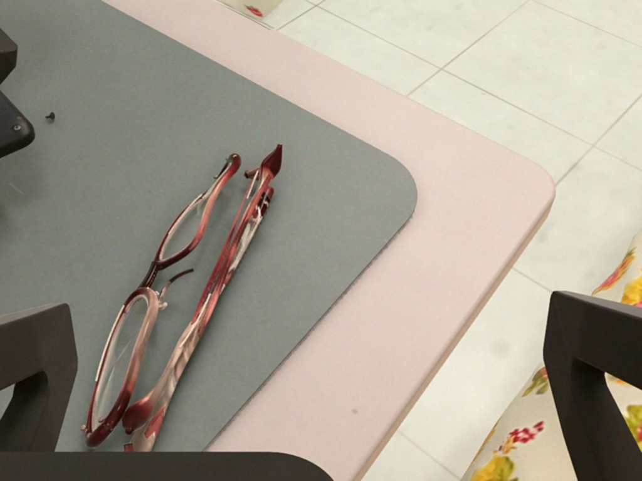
Check whether the distance from the camera to the red framed glasses at x=189, y=223 exceeds 60 centimeters. -> no
Say how much deeper pixel x=91, y=168 sits than pixel x=239, y=404. -> 7.5 centimeters
Estimate the distance that separates pixel x=80, y=247 and the red framed glasses at x=189, y=223. -> 5.0 centimeters
